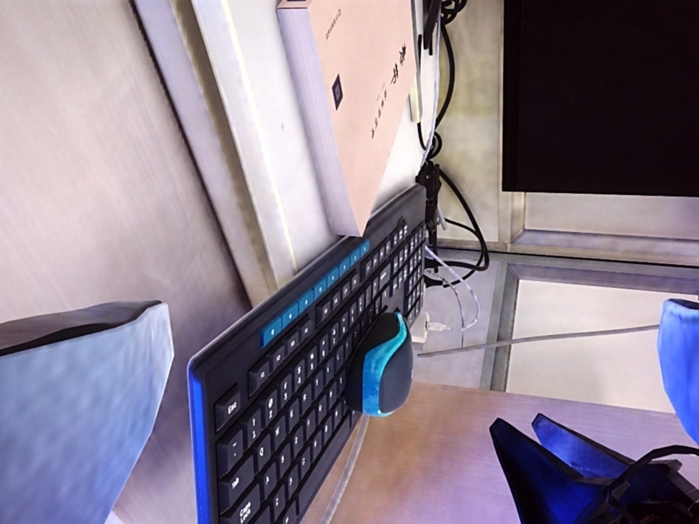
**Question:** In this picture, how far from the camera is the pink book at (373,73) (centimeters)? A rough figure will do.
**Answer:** 46

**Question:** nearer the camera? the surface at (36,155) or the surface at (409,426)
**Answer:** surface at (36,155)

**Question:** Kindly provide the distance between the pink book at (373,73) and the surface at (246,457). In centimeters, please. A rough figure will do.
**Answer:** 27

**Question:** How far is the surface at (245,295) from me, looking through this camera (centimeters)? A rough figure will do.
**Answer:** 48

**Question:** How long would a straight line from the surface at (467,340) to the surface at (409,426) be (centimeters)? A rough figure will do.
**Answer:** 24

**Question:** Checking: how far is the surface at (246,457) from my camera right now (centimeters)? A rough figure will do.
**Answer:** 31

